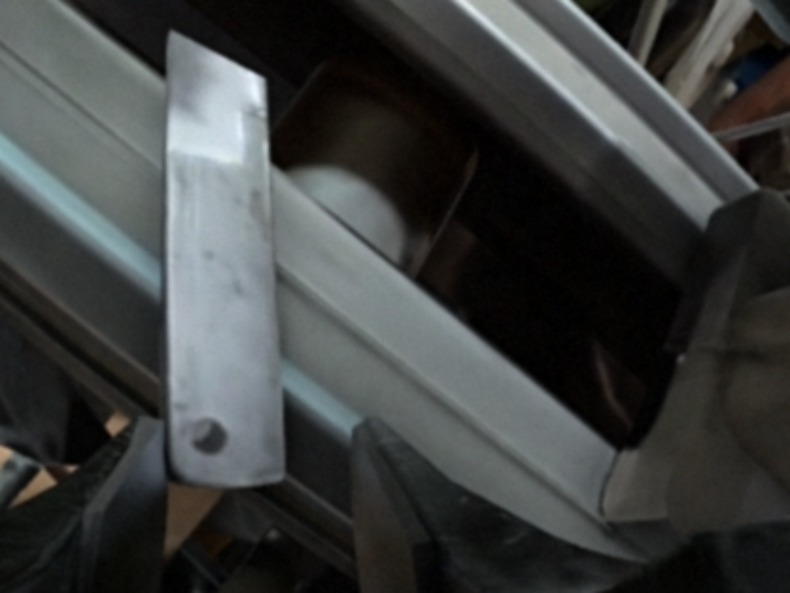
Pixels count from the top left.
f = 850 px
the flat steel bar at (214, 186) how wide 23 mm
